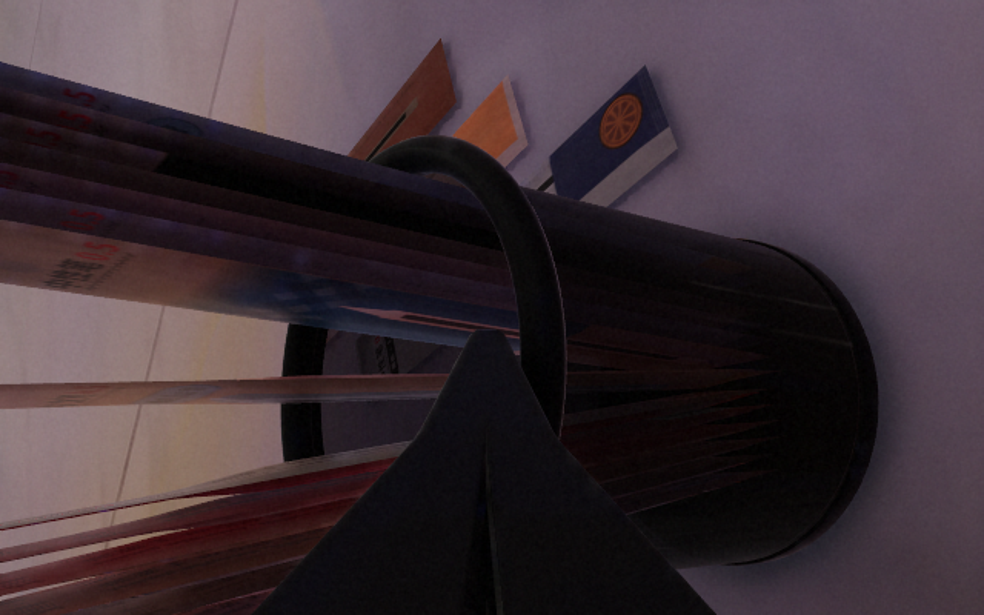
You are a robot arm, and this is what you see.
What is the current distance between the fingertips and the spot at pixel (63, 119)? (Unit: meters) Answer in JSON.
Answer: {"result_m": 0.070}
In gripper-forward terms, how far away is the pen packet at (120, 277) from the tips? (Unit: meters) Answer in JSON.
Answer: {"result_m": 0.012}
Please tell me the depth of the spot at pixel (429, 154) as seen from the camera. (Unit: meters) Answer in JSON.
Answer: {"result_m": 0.157}
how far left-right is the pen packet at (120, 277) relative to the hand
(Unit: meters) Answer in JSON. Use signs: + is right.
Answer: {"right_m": -0.057}
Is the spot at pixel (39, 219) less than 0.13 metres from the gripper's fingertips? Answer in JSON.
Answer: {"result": true}
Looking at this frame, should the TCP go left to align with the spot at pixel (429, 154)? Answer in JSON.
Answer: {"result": true}
